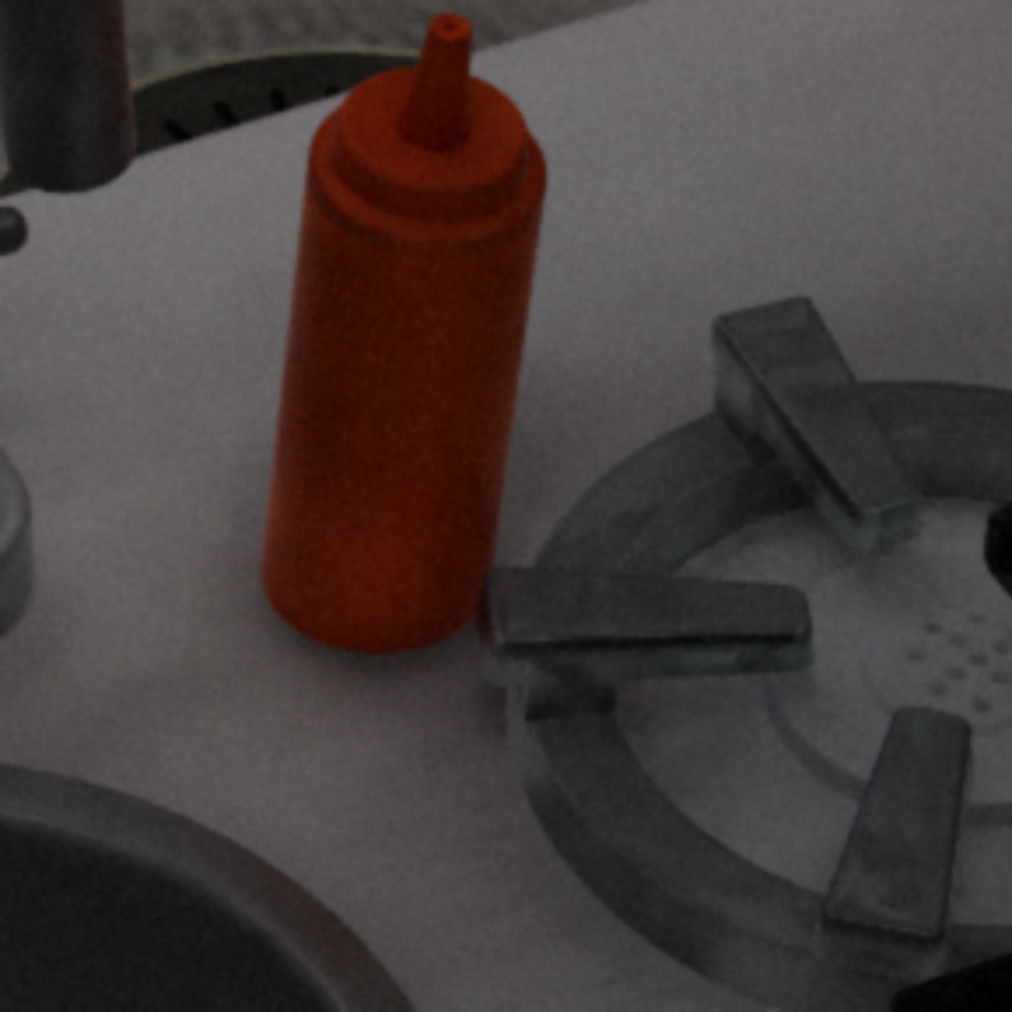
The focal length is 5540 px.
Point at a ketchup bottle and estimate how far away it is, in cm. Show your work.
Pixel: (449, 337)
Opposite edges: (280, 405), (511, 437)
Size in pixels = sqrt((511 - 280)**2 + (437 - 405)**2) = 233 px
Physical size ~ 3.5 cm
Distance = focal length * physical size / size in pixels = 5540 * 3.5 / 233 = 83.2 cm
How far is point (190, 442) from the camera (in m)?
0.887
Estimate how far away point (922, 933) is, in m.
0.766
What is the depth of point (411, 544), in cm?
83.2
